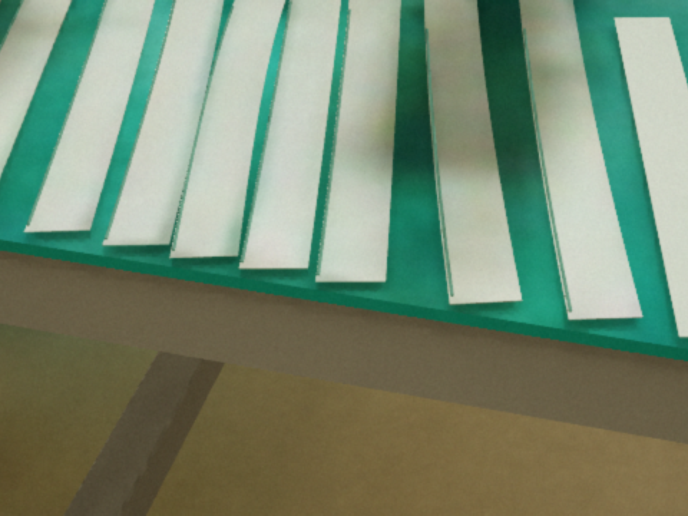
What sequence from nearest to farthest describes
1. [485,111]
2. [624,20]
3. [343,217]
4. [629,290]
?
1. [629,290]
2. [343,217]
3. [485,111]
4. [624,20]

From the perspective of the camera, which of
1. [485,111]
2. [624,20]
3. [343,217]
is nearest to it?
[343,217]

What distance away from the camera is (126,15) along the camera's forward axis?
0.324m

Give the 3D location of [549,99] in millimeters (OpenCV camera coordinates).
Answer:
(47, -36, 283)

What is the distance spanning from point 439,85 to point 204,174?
0.200ft

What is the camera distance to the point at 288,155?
272 millimetres

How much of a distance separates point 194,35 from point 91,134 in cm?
4.7

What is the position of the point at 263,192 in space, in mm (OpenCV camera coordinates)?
(-17, -14, 261)

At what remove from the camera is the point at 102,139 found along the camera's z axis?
11.01 inches

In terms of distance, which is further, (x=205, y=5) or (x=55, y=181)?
(x=205, y=5)

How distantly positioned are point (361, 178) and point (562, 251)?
0.156 feet

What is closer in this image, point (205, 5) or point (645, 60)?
point (645, 60)

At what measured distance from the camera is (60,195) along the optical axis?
0.263 m

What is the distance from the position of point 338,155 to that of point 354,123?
0.49 inches

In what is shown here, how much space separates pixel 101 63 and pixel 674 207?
14.3 centimetres

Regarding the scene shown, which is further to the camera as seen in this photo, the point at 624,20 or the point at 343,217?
the point at 624,20

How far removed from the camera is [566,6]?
313 millimetres

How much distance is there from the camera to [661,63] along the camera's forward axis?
290mm

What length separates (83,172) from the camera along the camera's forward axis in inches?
10.62

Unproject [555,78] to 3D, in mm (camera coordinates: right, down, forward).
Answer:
(49, -42, 290)

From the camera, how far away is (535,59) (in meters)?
0.296

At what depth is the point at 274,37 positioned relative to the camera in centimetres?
31.1
